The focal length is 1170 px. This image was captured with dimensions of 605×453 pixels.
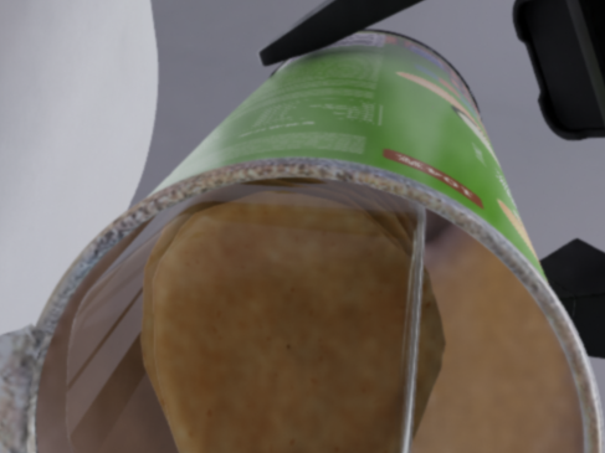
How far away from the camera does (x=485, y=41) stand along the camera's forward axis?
3.582 ft

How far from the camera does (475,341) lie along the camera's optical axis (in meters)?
0.234

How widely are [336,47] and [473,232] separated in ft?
0.524

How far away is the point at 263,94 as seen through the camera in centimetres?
21.9

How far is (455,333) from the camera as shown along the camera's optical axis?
0.250 metres

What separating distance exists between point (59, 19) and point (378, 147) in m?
0.290

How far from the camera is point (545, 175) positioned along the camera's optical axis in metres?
0.989

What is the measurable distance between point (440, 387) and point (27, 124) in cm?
22.3

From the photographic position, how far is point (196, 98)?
1044 millimetres

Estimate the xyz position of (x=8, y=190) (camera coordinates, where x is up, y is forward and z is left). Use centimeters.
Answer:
(1.2, 39.5, 10.0)

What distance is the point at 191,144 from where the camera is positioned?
100.9 centimetres

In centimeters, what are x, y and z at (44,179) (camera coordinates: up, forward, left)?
(1.7, 42.9, 9.5)

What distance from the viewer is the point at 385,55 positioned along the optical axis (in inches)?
10.55

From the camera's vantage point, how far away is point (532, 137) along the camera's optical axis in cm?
101.6

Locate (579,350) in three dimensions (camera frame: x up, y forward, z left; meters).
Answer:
(-0.014, 0.132, -0.031)
